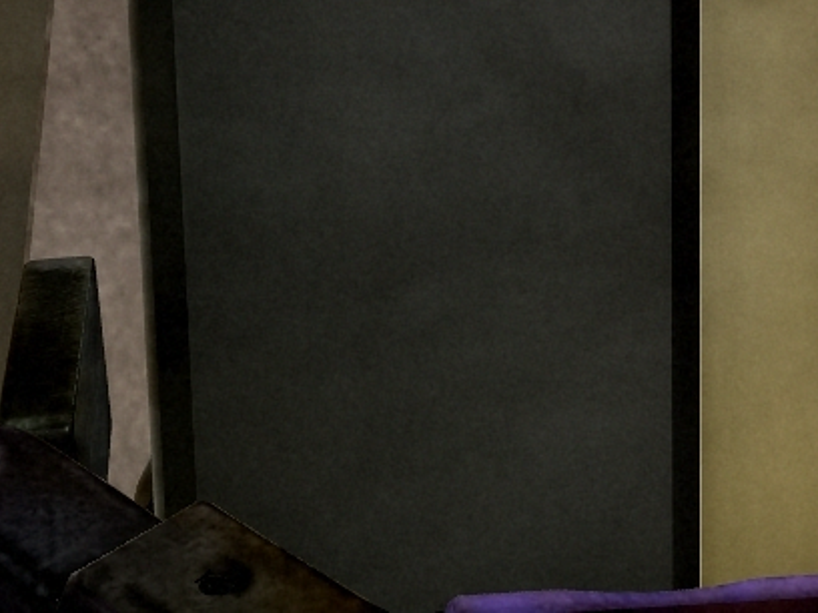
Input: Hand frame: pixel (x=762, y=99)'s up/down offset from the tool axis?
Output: Moving 1.3 cm up aligns it.
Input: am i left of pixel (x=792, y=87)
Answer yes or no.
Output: yes
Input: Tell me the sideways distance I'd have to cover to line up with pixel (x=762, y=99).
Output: Probably 4.5 cm to the right.
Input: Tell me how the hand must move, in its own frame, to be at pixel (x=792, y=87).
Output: It's 4.9 cm to the right, 1.4 cm up and 2.8 cm forward in the gripper's frame.
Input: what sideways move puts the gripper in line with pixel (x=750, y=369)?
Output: Probably 4.4 cm to the right.
